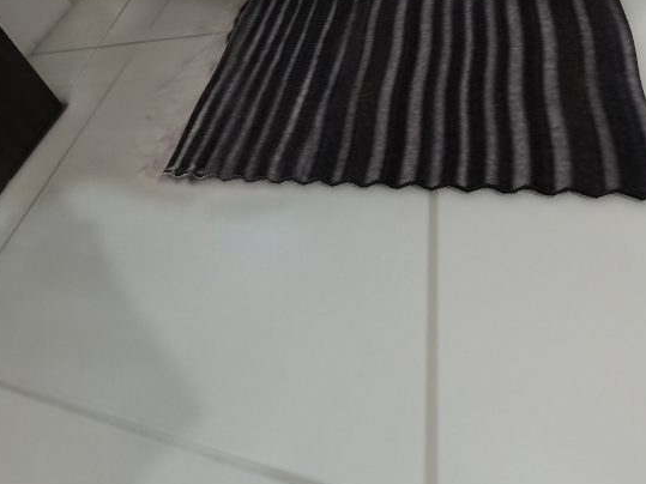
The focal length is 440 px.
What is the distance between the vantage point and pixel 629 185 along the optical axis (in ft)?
1.069

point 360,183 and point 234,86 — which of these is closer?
point 360,183

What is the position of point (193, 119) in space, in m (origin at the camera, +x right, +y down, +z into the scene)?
(-0.142, -0.132, 0.439)

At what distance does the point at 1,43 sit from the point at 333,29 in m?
0.376

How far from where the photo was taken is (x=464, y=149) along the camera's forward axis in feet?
1.188

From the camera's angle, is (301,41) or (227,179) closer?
(227,179)

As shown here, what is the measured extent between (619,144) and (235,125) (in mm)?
304

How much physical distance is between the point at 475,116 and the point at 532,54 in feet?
0.285

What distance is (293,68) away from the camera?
1.496 feet

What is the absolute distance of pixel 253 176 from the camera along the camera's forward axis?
0.381 metres

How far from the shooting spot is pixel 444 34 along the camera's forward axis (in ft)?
1.455

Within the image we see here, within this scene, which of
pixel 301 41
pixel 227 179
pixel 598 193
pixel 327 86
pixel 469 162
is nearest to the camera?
pixel 598 193

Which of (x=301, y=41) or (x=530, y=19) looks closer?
(x=530, y=19)

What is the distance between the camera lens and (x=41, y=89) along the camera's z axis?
47.6cm

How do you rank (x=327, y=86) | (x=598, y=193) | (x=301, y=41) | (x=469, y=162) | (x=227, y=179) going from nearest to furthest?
(x=598, y=193)
(x=469, y=162)
(x=227, y=179)
(x=327, y=86)
(x=301, y=41)

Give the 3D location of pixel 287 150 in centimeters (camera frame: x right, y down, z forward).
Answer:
(-3.7, -8.4, 39.2)

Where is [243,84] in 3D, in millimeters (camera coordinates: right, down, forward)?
(-90, -172, 456)

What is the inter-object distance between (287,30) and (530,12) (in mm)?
242

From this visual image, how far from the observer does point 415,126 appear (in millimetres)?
383

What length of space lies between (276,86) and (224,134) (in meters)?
0.078

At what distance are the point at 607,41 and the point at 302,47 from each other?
26.8cm

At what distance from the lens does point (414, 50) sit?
438 millimetres

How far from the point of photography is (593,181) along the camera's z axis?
0.331m
